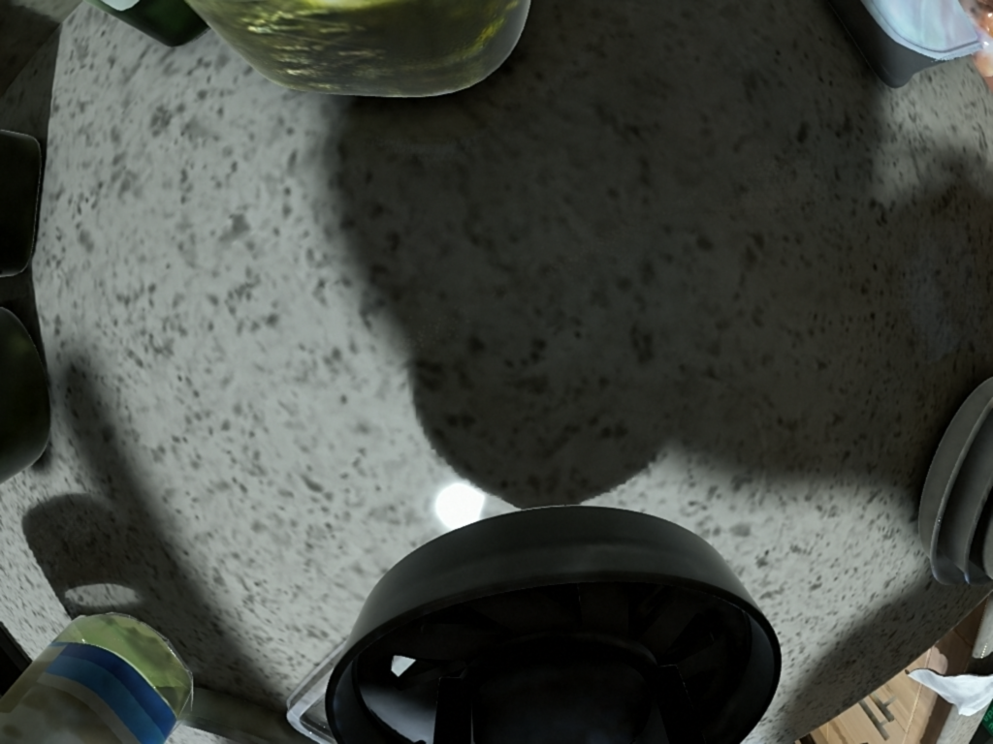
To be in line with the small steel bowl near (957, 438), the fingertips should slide 8.5 in to the right.
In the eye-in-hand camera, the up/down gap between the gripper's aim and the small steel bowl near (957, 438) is 0.9 in up.
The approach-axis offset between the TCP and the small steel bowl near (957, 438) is 3.1 in.
